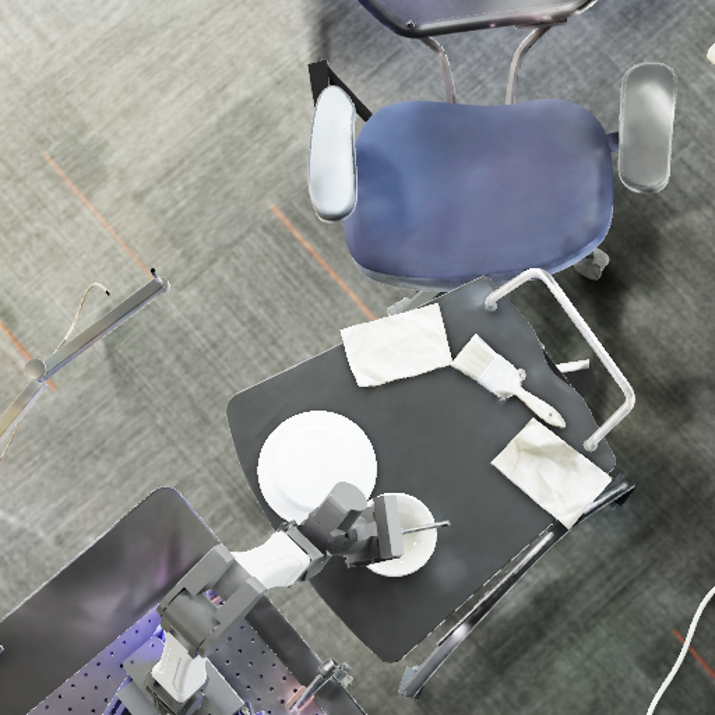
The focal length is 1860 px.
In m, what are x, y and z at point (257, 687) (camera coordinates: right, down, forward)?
(-0.153, 0.506, 2.852)

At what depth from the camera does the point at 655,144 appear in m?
3.190

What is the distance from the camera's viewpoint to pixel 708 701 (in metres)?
3.565

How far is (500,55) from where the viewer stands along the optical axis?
392.1 cm

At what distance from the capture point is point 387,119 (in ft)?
11.066

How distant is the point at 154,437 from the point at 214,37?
34.63 inches

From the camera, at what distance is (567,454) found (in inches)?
117.73

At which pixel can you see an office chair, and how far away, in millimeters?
[422, 208], 3326 millimeters

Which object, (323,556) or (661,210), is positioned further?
(661,210)

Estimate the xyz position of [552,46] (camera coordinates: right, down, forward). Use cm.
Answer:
(41.0, -65.4, 391.7)

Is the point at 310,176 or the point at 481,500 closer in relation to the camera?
the point at 481,500

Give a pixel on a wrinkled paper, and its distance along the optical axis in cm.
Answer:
(374, 360), 305.3 cm

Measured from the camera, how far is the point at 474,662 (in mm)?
3615

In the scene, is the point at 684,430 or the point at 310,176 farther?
the point at 684,430

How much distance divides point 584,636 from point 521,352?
80.8 centimetres

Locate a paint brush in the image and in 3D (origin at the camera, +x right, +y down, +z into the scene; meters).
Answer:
(507, 379), at (0.244, 0.035, 3.024)

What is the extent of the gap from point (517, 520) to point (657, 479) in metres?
0.776

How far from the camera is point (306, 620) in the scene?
3.658m

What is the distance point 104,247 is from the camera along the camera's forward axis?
3.879 metres

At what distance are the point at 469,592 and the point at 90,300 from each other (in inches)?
49.52
